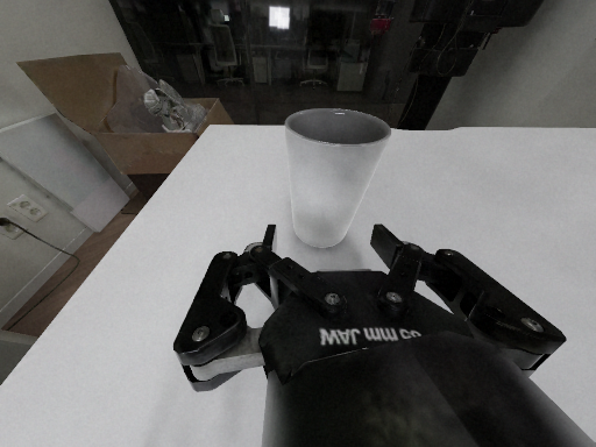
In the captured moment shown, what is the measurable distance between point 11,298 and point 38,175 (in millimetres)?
585

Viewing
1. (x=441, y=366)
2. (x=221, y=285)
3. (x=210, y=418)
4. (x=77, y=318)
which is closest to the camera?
(x=441, y=366)

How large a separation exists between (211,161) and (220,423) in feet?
1.199

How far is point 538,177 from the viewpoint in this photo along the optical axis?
34.2 cm

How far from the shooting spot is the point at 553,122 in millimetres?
1074

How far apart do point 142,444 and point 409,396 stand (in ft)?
0.579

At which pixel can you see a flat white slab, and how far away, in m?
(50,170), 0.920 m

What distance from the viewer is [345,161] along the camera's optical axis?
124mm

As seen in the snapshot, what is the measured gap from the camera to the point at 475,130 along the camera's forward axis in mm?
507

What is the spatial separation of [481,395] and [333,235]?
0.539 feet

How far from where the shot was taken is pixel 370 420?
30 millimetres

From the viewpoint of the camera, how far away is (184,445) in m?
0.111

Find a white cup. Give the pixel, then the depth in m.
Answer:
(339, 162), 0.124 m

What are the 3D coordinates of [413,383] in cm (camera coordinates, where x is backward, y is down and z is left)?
(-3.2, 2.9, -2.1)

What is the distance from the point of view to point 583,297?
0.182 meters

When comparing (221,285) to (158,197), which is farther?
(158,197)

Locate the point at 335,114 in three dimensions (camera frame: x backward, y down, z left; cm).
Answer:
(-17.4, -10.6, -3.7)

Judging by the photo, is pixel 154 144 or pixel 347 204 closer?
pixel 347 204

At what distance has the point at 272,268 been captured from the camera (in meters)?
0.092
